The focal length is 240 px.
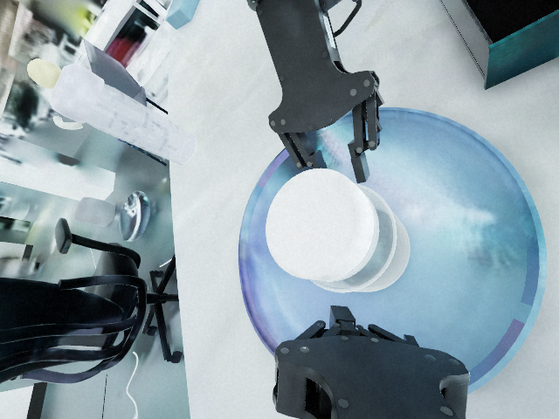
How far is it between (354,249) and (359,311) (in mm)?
115

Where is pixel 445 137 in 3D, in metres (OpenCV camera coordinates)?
(0.131, -0.057, 0.192)

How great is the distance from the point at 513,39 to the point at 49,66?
49.1cm

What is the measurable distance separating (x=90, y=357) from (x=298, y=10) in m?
1.40

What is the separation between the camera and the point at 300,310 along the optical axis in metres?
0.24

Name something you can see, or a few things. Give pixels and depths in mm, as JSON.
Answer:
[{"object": "black office chair", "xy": [39, 314], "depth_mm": 917}, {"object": "water bottle", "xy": [120, 113], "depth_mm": 369}, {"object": "light blue block", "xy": [175, 14], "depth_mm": 701}]

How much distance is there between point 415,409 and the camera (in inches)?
3.42

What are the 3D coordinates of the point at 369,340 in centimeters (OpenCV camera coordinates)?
(4.7, 6.9, 12.9)

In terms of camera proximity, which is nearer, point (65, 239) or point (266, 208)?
point (266, 208)

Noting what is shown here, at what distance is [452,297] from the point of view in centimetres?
17.6

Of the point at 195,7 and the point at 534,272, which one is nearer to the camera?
the point at 534,272

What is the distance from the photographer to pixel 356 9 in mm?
176

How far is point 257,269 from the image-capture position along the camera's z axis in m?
0.28

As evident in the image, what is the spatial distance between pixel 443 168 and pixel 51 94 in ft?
1.54

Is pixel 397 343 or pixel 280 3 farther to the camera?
pixel 280 3

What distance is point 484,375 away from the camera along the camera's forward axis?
0.14 meters

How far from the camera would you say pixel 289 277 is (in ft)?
0.87

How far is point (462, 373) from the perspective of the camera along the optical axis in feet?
0.35
